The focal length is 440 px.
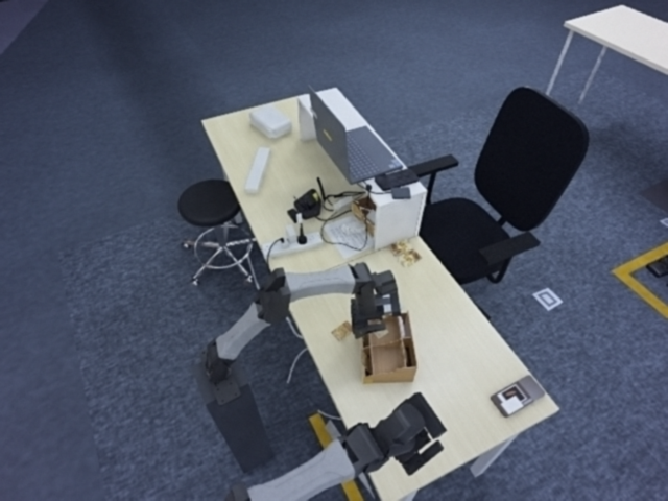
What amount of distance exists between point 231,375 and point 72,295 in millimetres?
1621

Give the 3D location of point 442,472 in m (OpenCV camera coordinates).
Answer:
(0.295, 0.605, 1.204)

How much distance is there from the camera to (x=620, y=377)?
2167mm

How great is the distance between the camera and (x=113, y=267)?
2.62 meters

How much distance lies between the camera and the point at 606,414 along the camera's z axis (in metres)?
2.05

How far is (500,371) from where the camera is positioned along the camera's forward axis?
1.40 meters

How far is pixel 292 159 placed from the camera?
2.11m

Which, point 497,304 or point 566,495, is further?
point 497,304

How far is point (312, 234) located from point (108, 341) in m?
1.34

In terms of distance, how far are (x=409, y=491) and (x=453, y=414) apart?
25.4 centimetres

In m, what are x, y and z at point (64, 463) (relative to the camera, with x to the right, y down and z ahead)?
(-1.168, 0.924, 1.910)

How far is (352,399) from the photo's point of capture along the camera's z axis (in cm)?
133.8

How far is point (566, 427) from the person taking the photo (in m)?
2.01

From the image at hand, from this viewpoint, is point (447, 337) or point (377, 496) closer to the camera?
point (447, 337)

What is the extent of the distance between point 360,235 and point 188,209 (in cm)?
98.8

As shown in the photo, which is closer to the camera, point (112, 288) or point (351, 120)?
point (351, 120)

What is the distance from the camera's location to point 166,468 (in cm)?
189.8

